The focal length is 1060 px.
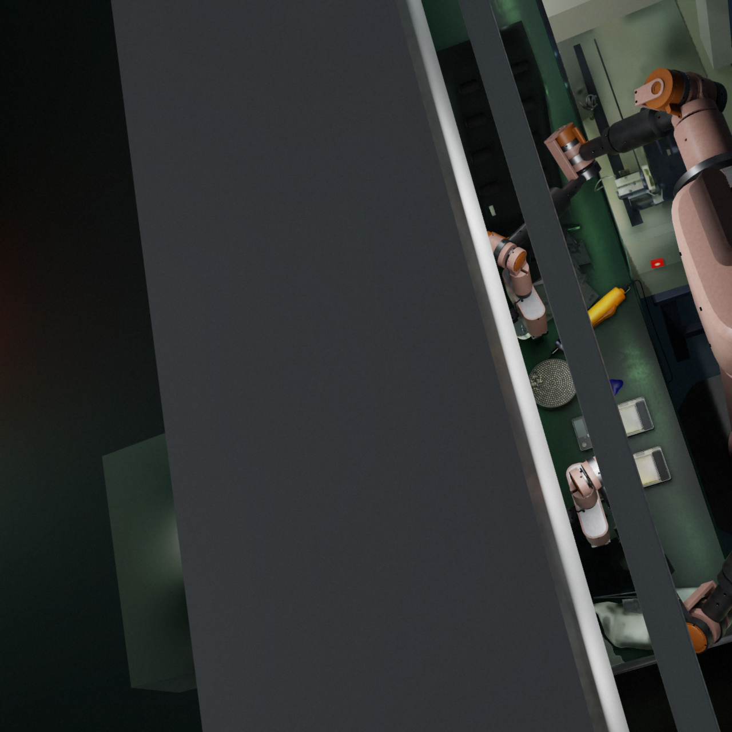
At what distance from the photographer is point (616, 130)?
85.77 inches

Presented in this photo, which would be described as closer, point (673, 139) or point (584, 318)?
point (584, 318)

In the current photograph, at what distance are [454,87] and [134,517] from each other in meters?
1.37

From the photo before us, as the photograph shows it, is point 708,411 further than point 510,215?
Yes

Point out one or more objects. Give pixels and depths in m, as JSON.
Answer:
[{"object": "orange electric screwdriver", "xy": [605, 310], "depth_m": 2.362}]

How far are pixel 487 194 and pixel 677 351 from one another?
0.80 meters

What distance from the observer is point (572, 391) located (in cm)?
234.0

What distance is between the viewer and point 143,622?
2553mm

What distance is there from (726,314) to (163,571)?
4.921ft

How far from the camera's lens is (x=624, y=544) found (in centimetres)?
145.8

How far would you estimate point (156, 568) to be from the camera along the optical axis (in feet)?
8.49

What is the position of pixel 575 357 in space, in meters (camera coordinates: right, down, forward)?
(0.312, -0.012, 1.572)

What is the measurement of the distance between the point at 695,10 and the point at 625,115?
319 millimetres

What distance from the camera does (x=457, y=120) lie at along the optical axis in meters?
2.68

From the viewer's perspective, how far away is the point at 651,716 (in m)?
1.94

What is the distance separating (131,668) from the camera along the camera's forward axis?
2.52m

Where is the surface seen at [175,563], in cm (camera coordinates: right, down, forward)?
(-46.5, 48.1, 257.5)

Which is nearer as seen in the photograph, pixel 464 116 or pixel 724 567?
pixel 724 567
